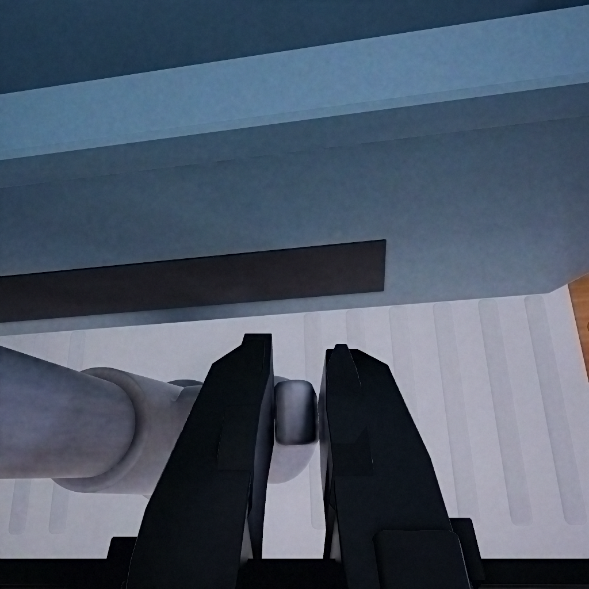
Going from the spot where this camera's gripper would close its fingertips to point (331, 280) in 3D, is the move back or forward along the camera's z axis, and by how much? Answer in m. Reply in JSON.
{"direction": "forward", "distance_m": 0.021}

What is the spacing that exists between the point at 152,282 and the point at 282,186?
0.191ft

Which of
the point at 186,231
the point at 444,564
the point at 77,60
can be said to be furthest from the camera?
the point at 77,60

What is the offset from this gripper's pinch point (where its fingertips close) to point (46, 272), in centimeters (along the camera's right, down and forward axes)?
(-5.1, -2.1, 0.1)

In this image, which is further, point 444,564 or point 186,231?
point 186,231

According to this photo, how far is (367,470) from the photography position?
76 mm

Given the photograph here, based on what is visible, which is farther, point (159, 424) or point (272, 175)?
point (159, 424)

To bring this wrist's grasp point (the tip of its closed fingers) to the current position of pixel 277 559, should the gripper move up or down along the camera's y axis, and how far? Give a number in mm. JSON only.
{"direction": "down", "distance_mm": 21}

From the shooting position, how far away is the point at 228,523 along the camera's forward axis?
6.9 cm

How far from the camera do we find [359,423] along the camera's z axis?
0.271 ft

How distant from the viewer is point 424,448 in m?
0.079

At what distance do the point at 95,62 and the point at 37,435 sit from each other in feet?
0.251

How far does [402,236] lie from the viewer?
3.74 inches

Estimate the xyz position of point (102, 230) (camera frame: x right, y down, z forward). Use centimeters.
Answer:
(-3.1, -1.0, 8.3)

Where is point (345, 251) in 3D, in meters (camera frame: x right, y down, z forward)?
(0.010, -0.008, 0.101)

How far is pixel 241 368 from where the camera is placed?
0.295 ft

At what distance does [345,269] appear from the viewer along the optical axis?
0.116 m

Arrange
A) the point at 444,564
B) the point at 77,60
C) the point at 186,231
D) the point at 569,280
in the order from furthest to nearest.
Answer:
the point at 569,280, the point at 77,60, the point at 186,231, the point at 444,564

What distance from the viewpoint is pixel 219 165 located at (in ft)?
0.206

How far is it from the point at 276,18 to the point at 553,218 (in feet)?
0.204

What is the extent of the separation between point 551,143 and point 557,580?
5.9 cm

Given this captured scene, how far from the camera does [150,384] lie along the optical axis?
15.7 centimetres

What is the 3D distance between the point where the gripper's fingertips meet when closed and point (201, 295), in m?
0.043

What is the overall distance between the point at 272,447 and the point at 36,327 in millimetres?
109

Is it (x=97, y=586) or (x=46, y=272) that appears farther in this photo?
(x=46, y=272)

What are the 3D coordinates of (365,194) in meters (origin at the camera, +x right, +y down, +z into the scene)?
(0.010, -0.014, 0.074)

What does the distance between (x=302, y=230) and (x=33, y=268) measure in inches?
2.18
